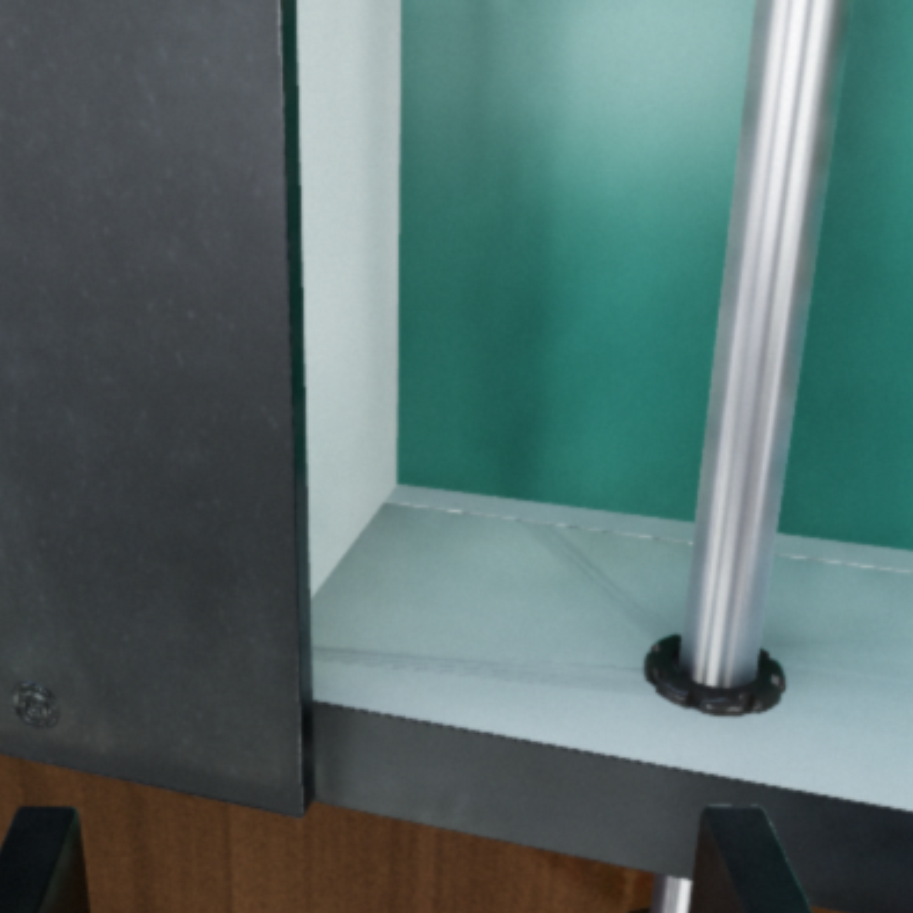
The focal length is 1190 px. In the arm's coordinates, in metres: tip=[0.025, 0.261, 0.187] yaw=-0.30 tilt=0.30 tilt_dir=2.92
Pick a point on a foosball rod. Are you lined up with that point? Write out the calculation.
Foosball rod: pixel (782, 61)
Going straight down, the gripper lands at: (591, 388)
Error right in the image ≈ 0.039 m
Error up in the image ≈ 0.088 m
Image right, in the arm's axes = (cos(yaw), sin(yaw)) = (cos(-0.30), sin(-0.30)) = (0.955, -0.296)
Image up, in the arm's axes = (-sin(yaw), cos(yaw)) = (0.296, 0.955)
Move = error right * image right + error up * image up = 0.039 * (0.955, -0.296) + 0.088 * (0.296, 0.955) = (0.063, 0.072) m
Goal = tip + move = (0.025, 0.261) + (0.063, 0.072) = (0.088, 0.333) m
Length of the move = sqrt(0.063^2 + 0.072^2) = 0.096 m
Lined up (within 0.02 m)? 0.096 >= 0.02, so no
